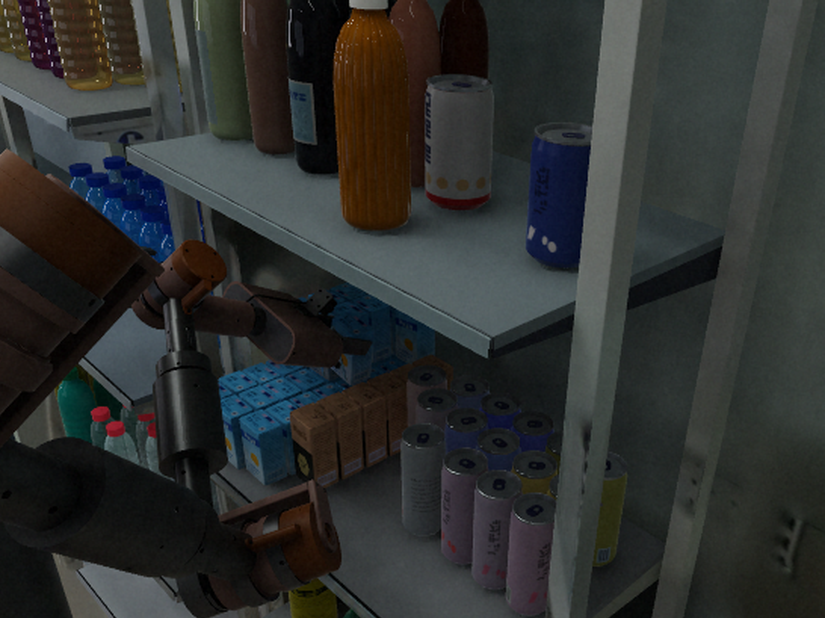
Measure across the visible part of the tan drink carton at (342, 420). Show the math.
True size ≈ 11.6 cm
Edge pixels: (334, 393), (358, 471)
Size in the image = √((358 − 334)² + (471 − 393)²) = 82 px
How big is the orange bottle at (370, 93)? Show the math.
True size ≈ 19.1 cm
Edge pixels: (369, 9), (374, 231)
Size in the image = √((374 − 369)² + (231 − 9)²) = 222 px
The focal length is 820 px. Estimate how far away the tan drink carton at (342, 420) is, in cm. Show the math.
Distance = focal length × true size ÷ size in the image = 820 × 11.6 ÷ 82 = 116.0 cm
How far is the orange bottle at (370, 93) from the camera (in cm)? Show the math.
Distance = focal length × true size ÷ size in the image = 820 × 19.1 ÷ 222 = 70.5 cm
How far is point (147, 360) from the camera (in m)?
1.36
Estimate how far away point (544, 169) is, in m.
0.69
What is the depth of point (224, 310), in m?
0.93
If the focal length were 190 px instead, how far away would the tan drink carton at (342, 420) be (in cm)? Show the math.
Distance = focal length × true size ÷ size in the image = 190 × 11.6 ÷ 82 = 26.9 cm
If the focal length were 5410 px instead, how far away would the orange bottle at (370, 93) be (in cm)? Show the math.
Distance = focal length × true size ÷ size in the image = 5410 × 19.1 ÷ 222 = 465.5 cm
